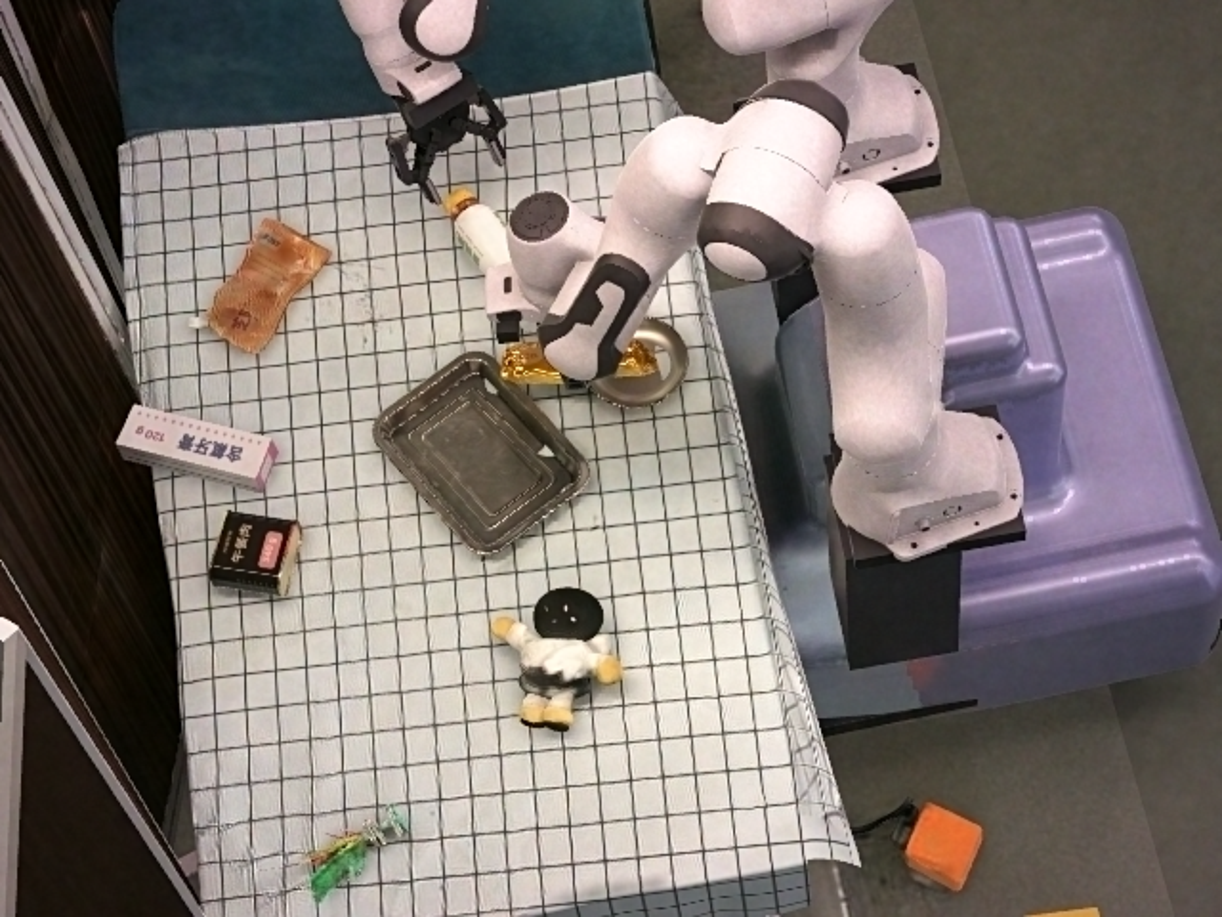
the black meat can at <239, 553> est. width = 0.10 m
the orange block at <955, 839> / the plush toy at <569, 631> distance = 0.87 m
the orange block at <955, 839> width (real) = 0.12 m
